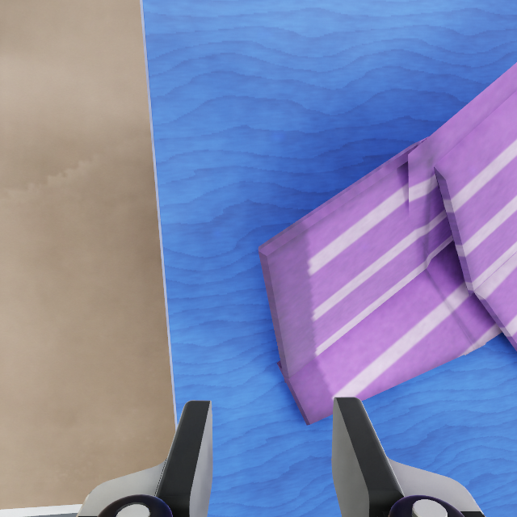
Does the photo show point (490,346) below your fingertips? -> No
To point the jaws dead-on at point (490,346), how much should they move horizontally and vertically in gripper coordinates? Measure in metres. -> 0.10 m right; 0.01 m down
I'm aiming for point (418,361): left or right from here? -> Right
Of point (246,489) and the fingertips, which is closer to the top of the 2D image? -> The fingertips
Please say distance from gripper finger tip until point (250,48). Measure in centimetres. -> 12 cm
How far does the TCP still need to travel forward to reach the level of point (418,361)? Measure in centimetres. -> 8 cm
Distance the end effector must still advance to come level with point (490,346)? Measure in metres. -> 0.09 m
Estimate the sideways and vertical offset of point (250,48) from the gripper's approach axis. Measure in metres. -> 0.01 m left; 0.11 m up
